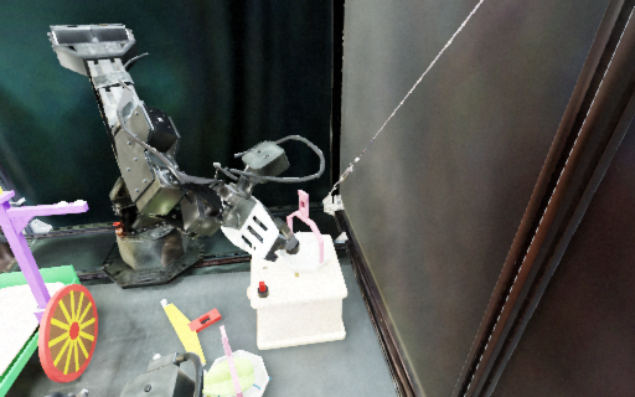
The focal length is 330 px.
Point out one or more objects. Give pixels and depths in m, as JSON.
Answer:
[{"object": "cart", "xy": [71, 329], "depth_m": 0.500}, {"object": "octagonal container", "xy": [320, 253], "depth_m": 0.534}]

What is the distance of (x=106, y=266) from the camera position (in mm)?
687

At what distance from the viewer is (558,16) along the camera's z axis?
0.654ft

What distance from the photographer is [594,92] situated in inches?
6.44

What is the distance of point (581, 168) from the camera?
17.1 centimetres

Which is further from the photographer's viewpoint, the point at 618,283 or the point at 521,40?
the point at 521,40

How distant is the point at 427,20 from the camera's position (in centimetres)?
35.2

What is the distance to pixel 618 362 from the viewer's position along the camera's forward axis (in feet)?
0.601

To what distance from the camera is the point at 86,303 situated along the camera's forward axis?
0.547 meters

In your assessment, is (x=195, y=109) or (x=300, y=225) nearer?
(x=195, y=109)

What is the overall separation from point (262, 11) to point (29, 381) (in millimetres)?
738

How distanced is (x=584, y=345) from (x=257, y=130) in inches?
26.89

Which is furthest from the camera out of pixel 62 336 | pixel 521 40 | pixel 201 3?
pixel 201 3

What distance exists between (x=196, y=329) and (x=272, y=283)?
172 mm

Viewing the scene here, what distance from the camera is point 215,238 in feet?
2.649

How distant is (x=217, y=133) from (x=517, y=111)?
661 millimetres

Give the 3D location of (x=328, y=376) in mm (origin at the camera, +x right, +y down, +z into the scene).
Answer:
(16, 277, 516)

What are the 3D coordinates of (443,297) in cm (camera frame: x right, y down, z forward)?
(14.2, 11.1, 37.4)
